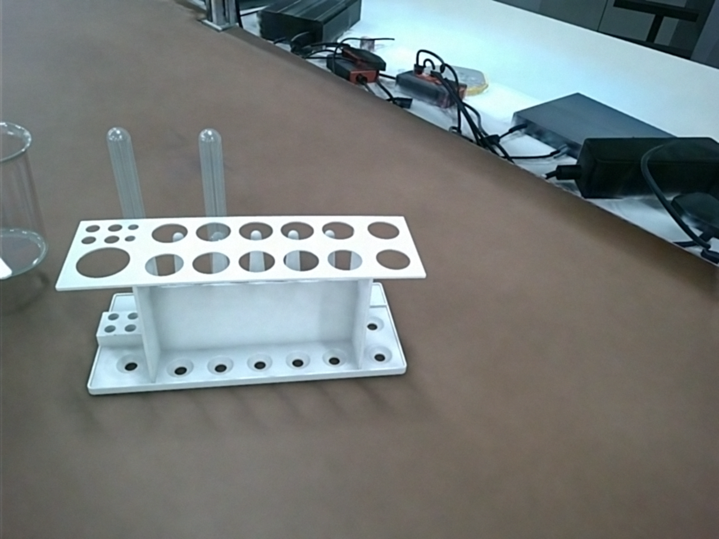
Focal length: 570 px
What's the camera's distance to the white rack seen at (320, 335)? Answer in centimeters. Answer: 43.5
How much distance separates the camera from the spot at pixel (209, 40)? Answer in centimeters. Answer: 101.9
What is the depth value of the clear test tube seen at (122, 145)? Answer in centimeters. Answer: 36.6
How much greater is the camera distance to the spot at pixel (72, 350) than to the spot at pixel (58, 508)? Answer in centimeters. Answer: 9.4
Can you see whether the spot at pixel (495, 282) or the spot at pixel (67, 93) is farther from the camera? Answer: spot at pixel (67, 93)
